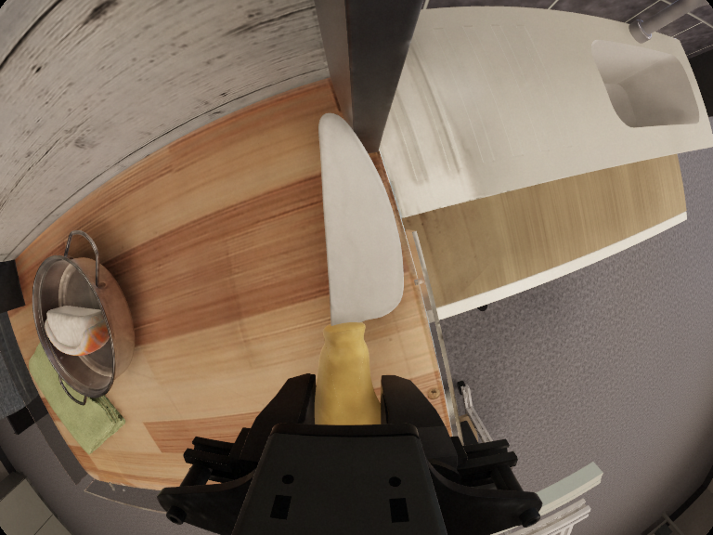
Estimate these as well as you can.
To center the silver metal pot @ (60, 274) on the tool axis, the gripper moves 0.21 m to the left and 0.04 m up.
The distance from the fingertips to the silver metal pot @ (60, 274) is 0.22 m.
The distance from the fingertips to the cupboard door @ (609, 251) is 0.34 m.
